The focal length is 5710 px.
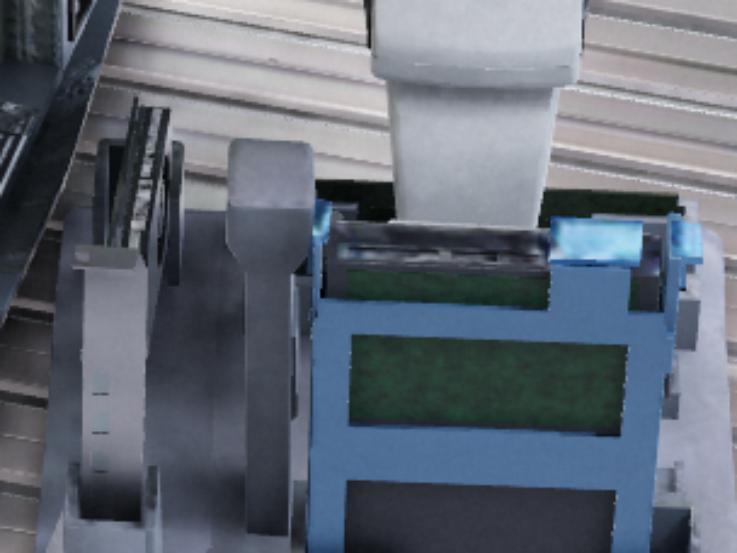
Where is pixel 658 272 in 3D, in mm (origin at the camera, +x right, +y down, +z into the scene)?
(84, -1, 1653)

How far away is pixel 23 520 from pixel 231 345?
0.100m

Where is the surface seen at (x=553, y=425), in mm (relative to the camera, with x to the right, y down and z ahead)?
(55, 44, 1695)

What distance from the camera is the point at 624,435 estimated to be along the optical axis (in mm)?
1693

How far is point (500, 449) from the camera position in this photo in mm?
1699

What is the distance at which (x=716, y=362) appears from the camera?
6.071 feet

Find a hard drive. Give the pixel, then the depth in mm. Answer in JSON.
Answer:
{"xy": [510, 462], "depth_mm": 1702}

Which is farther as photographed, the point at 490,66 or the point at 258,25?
the point at 258,25

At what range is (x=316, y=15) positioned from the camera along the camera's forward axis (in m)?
1.983

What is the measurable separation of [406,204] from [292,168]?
44mm

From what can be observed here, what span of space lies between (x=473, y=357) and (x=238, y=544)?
5.64 inches

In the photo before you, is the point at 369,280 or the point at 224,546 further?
the point at 224,546

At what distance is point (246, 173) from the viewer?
1709 mm

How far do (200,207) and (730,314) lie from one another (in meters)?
0.182

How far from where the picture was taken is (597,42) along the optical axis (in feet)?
6.486

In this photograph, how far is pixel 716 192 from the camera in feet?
6.308

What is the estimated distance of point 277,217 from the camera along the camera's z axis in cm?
170.0

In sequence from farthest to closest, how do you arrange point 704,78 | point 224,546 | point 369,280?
1. point 704,78
2. point 224,546
3. point 369,280
